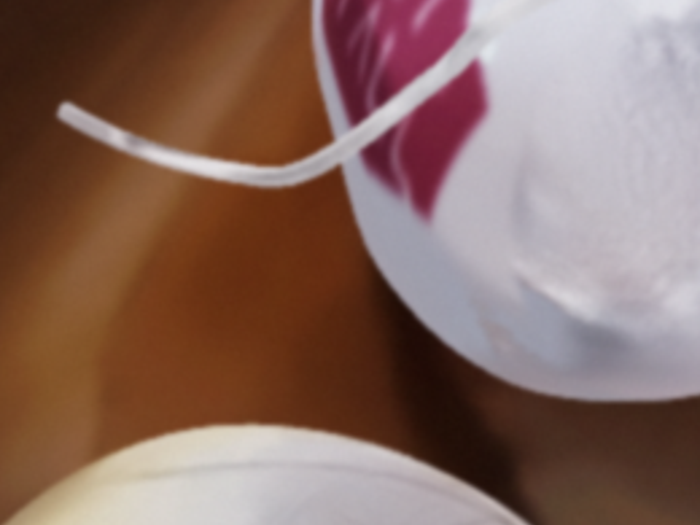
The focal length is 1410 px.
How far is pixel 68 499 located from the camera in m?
0.371

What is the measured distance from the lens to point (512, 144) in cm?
40.6

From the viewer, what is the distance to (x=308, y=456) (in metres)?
0.371

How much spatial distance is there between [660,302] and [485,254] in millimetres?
51

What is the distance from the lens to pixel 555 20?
40.3 cm

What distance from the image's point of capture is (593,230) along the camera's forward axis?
15.77 inches

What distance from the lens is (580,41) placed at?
39.9 centimetres

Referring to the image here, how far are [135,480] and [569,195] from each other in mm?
144

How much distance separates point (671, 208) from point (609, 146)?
0.96 inches

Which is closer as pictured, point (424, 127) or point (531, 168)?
point (531, 168)

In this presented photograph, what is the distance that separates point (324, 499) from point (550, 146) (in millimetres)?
121

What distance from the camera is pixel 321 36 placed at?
19.71 inches

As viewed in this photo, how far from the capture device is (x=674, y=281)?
1.320ft

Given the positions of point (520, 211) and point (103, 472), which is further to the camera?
point (520, 211)

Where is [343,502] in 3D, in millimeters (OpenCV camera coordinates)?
(-2, 59, 351)

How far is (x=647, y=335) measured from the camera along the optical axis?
412 mm

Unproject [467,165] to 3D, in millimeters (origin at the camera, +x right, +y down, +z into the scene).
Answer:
(34, -29, 417)

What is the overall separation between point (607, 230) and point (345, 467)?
0.101 metres

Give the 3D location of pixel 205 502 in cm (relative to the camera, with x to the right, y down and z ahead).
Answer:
(-3.6, 5.9, 34.9)

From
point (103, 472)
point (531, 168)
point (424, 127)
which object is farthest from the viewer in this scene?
point (424, 127)

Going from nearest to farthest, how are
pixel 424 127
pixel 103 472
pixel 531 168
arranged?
pixel 103 472, pixel 531 168, pixel 424 127

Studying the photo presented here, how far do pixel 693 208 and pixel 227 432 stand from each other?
0.469 feet
